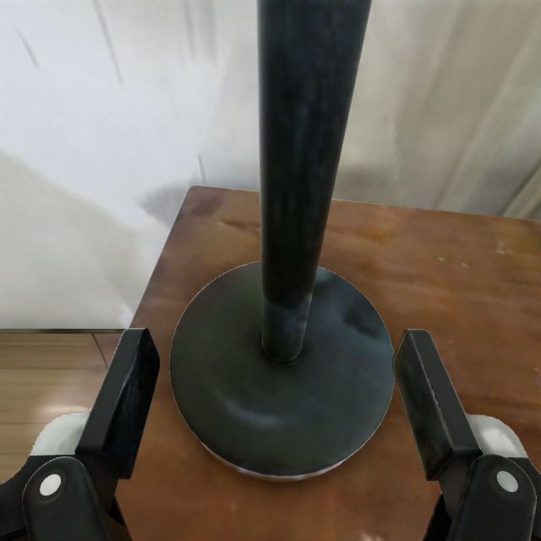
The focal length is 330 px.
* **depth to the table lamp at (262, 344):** 22 cm
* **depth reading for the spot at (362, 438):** 19 cm
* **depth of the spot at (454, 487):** 8 cm
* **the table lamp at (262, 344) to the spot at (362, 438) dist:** 8 cm
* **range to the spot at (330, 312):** 24 cm
